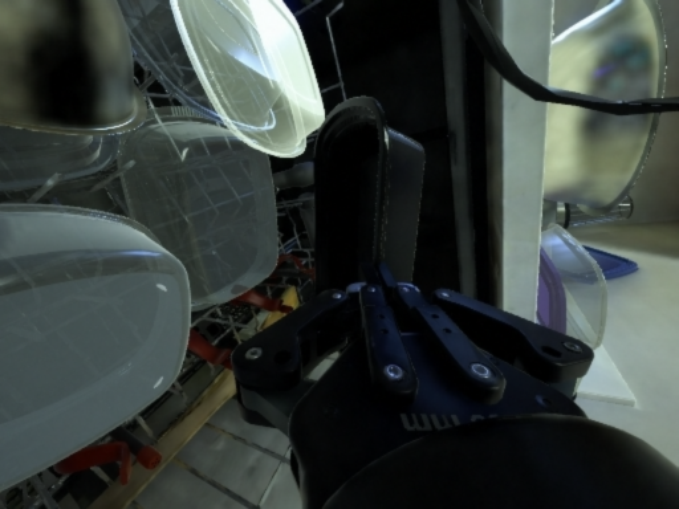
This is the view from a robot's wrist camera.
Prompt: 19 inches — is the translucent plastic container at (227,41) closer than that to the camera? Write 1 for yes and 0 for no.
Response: 1

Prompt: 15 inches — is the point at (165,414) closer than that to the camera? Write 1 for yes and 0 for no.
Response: 0

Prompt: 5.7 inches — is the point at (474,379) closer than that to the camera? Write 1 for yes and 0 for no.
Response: 1

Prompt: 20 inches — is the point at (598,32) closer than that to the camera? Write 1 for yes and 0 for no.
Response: 1

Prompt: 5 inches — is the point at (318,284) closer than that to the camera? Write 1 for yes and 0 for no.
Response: 0

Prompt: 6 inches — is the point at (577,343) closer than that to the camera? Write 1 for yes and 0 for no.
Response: 1

